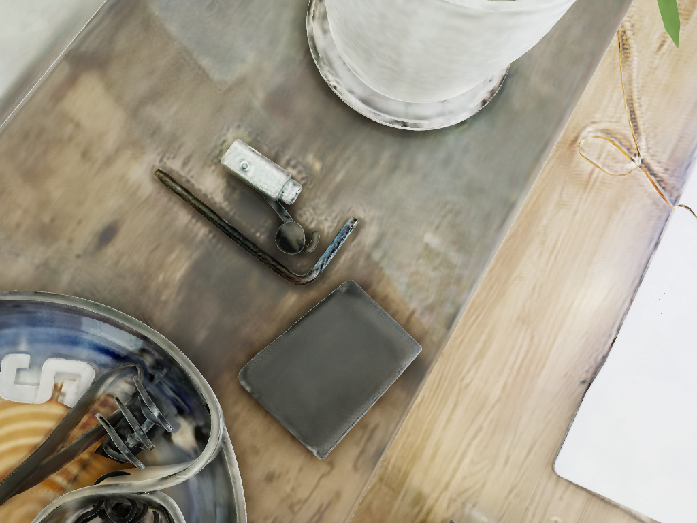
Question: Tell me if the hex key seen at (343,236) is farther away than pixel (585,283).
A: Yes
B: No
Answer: B: No

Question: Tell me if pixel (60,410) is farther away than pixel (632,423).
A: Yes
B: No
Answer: B: No

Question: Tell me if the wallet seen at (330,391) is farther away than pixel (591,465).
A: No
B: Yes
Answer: A: No

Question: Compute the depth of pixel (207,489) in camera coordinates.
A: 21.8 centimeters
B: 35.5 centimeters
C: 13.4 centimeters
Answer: B: 35.5 centimeters

